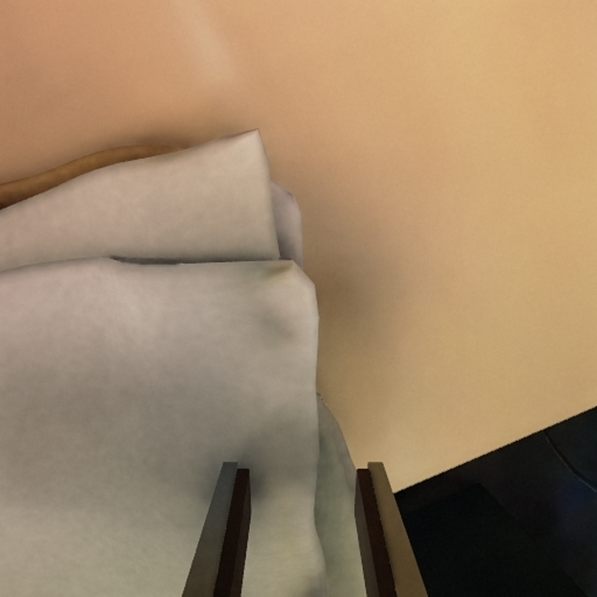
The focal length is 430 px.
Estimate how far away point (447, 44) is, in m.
0.199
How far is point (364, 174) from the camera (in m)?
0.206
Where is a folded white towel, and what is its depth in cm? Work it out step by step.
Position in the image: (164, 211)
Endpoints: (12, 204), (271, 194)
Span in pixels = sqrt((271 - 12)^2 + (204 - 194)^2) = 259 px
Real span ≈ 7.2 cm
Depth = focal length * real span / span in pixels = 430 * 7.2 / 259 = 12.0 cm
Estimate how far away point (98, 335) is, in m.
0.117
